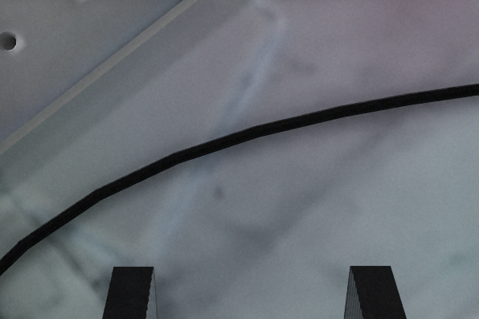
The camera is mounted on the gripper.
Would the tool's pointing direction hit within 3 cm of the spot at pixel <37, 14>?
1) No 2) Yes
1
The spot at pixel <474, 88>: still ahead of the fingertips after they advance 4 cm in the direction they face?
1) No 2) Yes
2
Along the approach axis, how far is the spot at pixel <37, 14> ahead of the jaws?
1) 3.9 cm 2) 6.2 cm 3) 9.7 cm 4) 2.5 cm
3
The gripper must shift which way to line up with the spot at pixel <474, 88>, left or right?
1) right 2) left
1
